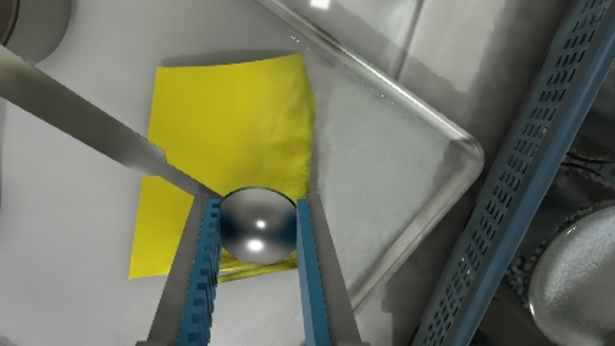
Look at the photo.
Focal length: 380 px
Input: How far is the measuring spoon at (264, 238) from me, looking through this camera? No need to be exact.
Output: about 11 centimetres
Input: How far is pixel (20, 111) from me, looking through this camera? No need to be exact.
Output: about 21 centimetres
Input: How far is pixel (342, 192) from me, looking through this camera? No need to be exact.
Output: about 23 centimetres
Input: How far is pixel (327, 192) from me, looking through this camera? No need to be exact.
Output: about 23 centimetres
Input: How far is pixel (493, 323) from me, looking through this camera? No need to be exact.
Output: about 24 centimetres
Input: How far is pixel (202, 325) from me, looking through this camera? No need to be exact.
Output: about 8 centimetres
